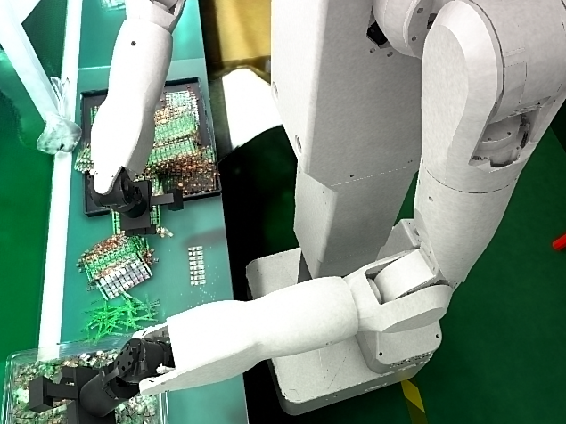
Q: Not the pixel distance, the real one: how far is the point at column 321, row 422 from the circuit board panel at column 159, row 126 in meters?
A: around 1.09 metres
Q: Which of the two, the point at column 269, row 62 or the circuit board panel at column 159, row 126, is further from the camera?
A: the point at column 269, row 62
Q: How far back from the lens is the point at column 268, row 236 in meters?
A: around 2.04 metres
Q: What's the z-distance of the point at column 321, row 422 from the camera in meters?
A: around 1.66 metres
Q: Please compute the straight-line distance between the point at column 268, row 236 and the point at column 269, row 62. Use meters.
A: around 0.69 metres
